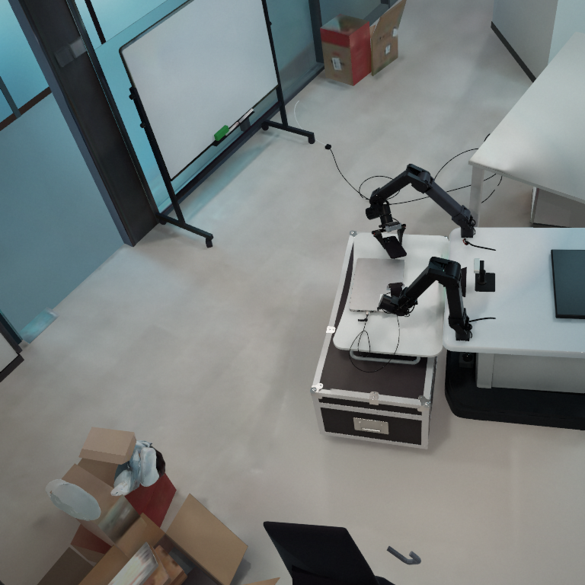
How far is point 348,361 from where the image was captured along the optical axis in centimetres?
294.4

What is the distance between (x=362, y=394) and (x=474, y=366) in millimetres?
742

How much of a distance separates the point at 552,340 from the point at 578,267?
401 mm

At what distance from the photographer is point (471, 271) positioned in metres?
2.85

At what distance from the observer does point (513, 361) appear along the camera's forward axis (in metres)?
2.95

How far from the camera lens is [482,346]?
2576 millimetres

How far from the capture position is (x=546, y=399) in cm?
305.9

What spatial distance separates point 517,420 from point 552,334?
0.70m

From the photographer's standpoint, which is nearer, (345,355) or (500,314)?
(500,314)

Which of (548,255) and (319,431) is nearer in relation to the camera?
(548,255)

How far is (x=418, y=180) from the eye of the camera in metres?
2.81

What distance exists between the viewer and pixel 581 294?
263.1 centimetres

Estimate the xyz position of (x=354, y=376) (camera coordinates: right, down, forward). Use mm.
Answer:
(280, 379, 2885)

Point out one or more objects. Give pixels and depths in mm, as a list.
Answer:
- black phone (394, 244): 3058 mm

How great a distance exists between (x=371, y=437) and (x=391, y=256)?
86.9 centimetres

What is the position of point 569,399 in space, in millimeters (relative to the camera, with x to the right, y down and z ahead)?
(1316, 509, 3043)

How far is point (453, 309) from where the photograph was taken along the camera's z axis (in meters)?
2.48

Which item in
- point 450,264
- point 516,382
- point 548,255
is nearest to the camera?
point 450,264
